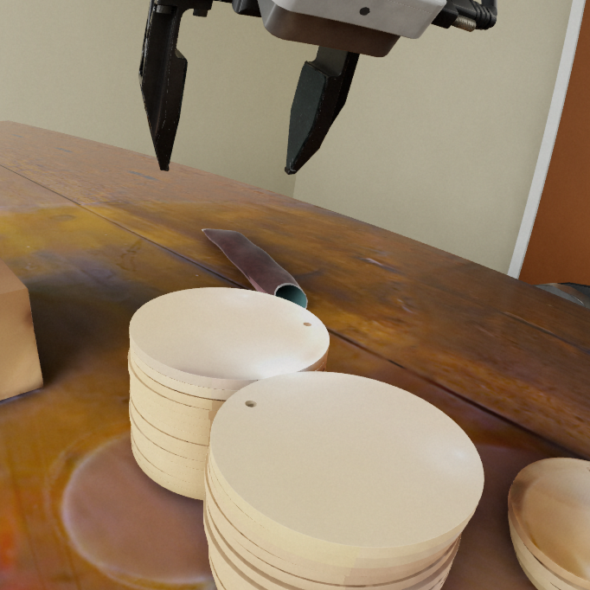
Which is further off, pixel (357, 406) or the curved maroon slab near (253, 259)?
curved maroon slab near (253, 259)

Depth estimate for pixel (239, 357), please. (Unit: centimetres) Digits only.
11.3

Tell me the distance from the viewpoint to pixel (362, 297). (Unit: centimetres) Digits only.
25.7

